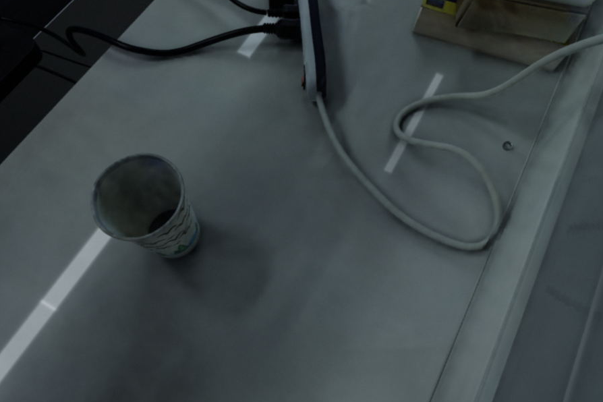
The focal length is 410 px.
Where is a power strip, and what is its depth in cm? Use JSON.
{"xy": [311, 9], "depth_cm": 56.2}
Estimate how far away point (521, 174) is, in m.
0.523
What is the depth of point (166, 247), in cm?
43.0
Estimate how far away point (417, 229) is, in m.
0.481
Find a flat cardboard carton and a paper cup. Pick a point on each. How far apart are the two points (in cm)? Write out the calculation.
Flat cardboard carton: pixel (549, 17), depth ≈ 51.1 cm
Paper cup: pixel (156, 200), depth ≈ 47.3 cm
Difference across the image ≈ 52.4 cm
Depth difference = 51.1 - 47.3 = 3.8 cm
Straight-line distance = √(difference across the image² + depth difference²) = √(52.4² + 3.8²) = 52.5 cm
